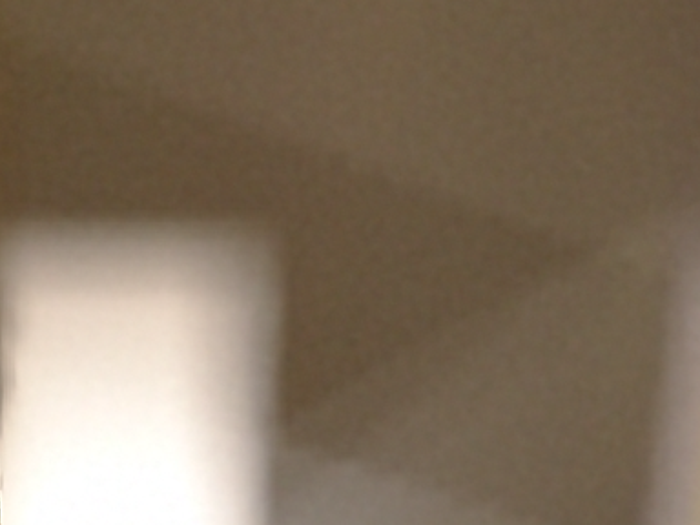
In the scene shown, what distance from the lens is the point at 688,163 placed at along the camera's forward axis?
0.093 metres

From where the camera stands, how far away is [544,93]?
0.091 m

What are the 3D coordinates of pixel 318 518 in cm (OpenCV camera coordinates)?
(-0.2, 1.5, 10.0)

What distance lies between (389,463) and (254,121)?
2.3cm

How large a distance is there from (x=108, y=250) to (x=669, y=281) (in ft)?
0.105

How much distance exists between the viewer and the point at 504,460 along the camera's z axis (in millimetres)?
99

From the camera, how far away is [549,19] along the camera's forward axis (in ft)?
0.293

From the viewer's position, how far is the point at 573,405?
3.86 inches

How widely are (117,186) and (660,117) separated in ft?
0.099

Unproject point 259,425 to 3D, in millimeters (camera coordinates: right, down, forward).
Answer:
(-5, 10, 97)

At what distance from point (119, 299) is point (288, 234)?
0.010 meters

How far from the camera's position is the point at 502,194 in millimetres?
93

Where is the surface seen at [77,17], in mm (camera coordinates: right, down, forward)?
(-15, -13, 88)

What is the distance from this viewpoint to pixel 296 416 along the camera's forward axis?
0.319 feet

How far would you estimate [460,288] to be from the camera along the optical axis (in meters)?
0.095

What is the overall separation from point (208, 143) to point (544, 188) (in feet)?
0.062

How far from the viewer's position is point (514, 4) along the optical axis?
89 millimetres
